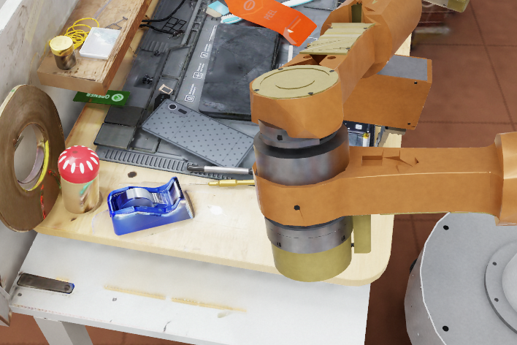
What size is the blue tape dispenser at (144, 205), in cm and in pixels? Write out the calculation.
Physical size: about 9.7 cm
Endpoints: (109, 214), (185, 196)
Size in pixels = sqrt((185 - 109)^2 + (214 - 196)^2) = 78 px
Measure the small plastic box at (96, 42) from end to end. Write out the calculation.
Physical size: about 4.2 cm
Endpoints: (84, 41), (116, 45)
Size in pixels = sqrt((116 - 84)^2 + (45 - 41)^2) = 32 px
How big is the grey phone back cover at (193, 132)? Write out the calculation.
Physical size: about 15.7 cm
Endpoints: (152, 113), (245, 156)
Size in pixels = sqrt((245 - 152)^2 + (156 - 113)^2) = 102 px
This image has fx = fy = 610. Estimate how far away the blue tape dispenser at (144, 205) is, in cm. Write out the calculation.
Distance = focal length * physical size / size in pixels = 610 * 9.7 / 78 = 75.9 cm
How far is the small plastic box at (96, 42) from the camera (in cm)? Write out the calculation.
Distance = focal length * physical size / size in pixels = 610 * 4.2 / 32 = 80.1 cm
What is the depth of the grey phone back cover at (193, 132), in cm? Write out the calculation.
Distance = focal length * physical size / size in pixels = 610 * 15.7 / 102 = 93.9 cm
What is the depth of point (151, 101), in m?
0.929
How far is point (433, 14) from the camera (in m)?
2.366
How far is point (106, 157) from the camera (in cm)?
86.2
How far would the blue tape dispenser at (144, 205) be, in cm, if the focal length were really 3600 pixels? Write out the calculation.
Distance = focal length * physical size / size in pixels = 3600 * 9.7 / 78 = 447.7 cm
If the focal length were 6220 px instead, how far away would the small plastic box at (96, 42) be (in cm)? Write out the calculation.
Distance = focal length * physical size / size in pixels = 6220 * 4.2 / 32 = 816.4 cm
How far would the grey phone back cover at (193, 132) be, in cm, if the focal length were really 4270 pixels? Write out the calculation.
Distance = focal length * physical size / size in pixels = 4270 * 15.7 / 102 = 657.2 cm
